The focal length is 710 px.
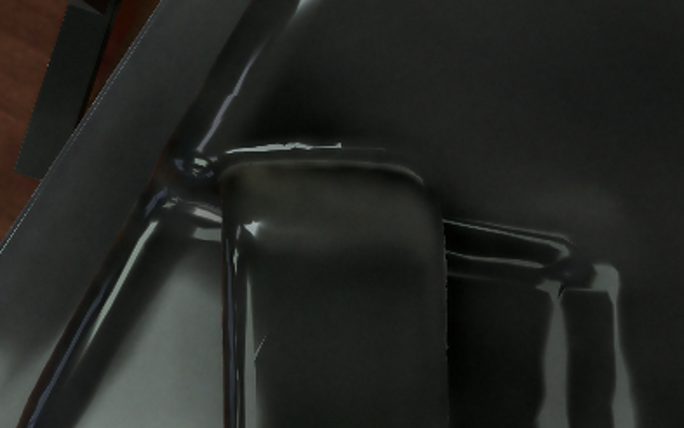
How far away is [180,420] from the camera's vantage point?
9.8 cm

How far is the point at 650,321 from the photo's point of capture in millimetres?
84

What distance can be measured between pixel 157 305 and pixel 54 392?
0.79 inches

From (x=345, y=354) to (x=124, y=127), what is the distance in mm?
76

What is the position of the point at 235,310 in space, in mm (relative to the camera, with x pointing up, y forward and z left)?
(-9, 69, 10)

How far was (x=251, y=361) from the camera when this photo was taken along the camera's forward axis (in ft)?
0.226

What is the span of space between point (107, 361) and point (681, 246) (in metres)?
0.076

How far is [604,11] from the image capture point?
8.5cm

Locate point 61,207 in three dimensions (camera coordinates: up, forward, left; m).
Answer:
(0.001, 0.128, 0.051)

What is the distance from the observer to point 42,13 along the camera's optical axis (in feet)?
3.648

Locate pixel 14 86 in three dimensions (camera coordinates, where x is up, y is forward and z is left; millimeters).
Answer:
(206, 1119, 528)

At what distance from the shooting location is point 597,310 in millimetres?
86

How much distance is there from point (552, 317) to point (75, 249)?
85mm

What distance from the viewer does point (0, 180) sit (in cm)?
112.7

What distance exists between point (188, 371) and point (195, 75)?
55mm

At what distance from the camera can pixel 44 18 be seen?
3.650 ft

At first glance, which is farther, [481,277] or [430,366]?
[481,277]

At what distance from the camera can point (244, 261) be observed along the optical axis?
68 millimetres
